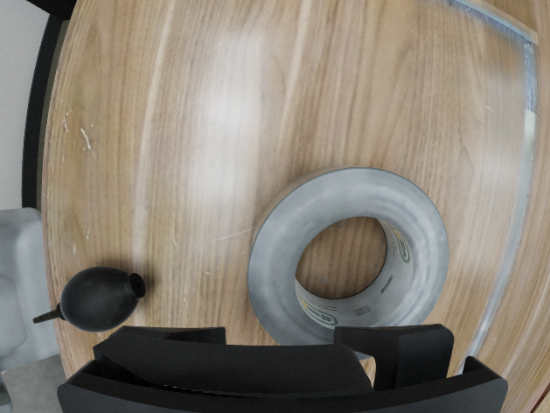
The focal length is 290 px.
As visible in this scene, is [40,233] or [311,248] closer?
[311,248]

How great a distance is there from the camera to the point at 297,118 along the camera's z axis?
207 mm

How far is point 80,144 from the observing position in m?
0.206

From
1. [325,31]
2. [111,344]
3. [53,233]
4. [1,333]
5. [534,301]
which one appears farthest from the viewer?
[1,333]

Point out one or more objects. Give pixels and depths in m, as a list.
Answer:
- gray tape roll [274, 283]: 0.174 m

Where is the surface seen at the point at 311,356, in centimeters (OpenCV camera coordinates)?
(0.9, 3.7, 6.4)

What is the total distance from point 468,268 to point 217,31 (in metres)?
0.300

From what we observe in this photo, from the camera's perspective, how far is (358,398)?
0.046 meters

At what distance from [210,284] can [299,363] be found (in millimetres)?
177

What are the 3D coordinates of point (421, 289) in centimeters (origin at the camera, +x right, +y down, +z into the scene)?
(10.0, 5.7, 17.7)

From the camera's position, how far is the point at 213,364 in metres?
0.062

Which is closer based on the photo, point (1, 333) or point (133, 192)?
point (133, 192)

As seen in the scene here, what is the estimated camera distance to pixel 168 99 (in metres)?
0.202

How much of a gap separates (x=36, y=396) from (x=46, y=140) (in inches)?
51.99

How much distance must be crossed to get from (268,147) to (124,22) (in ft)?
0.551

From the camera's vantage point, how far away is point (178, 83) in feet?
0.658

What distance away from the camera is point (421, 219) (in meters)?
0.169

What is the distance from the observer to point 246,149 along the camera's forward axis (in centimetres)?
21.0
